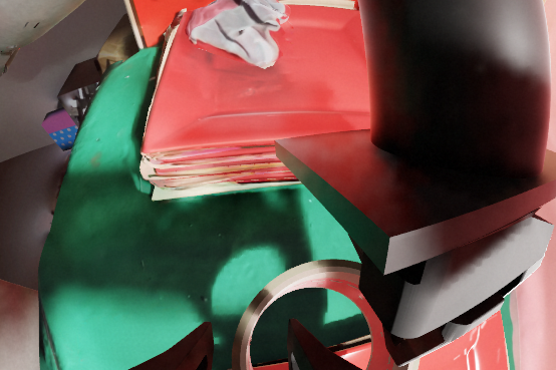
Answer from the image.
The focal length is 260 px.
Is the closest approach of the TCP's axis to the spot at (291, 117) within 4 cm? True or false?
false
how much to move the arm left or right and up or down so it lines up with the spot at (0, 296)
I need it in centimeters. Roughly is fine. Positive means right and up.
[-26, -5]
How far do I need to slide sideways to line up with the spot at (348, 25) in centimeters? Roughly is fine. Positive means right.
+12
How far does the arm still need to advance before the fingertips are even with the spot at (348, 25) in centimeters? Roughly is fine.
25
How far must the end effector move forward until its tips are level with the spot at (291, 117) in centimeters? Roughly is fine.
12
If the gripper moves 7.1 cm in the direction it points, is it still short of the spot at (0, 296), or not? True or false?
false
